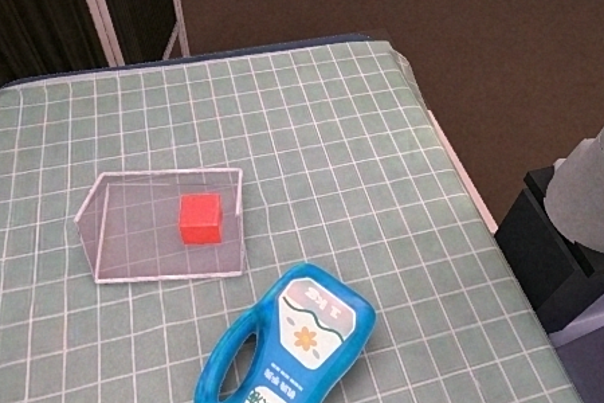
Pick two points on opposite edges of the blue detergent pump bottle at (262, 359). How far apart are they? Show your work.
Real size ≈ 12.9 cm
Edge pixels: (225, 333), (321, 401)
Size in pixels = √((321 − 225)² + (401 − 333)²) = 118 px
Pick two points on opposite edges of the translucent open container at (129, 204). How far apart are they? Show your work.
Real size ≈ 20.7 cm
Edge pixels: (76, 228), (242, 222)
Size in pixels = √((242 − 76)² + (228 − 222)²) = 166 px
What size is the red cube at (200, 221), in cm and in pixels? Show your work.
Real size ≈ 6.7 cm
Edge pixels: (200, 194), (200, 244)
Size in pixels = 244 − 194 = 50 px
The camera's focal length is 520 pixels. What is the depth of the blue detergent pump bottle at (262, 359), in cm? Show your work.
Depth = focal length × real size / size in pixels = 520 × 12.9 / 118 = 56.8 cm
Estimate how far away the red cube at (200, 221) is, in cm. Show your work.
Depth = focal length × real size / size in pixels = 520 × 6.7 / 50 = 69.7 cm
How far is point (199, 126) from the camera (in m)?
0.843
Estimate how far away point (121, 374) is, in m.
0.600
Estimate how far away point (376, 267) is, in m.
0.702
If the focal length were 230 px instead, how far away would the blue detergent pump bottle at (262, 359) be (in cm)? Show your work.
Depth = focal length × real size / size in pixels = 230 × 12.9 / 118 = 25.1 cm
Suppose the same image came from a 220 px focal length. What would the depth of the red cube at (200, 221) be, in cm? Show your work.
Depth = focal length × real size / size in pixels = 220 × 6.7 / 50 = 29.5 cm
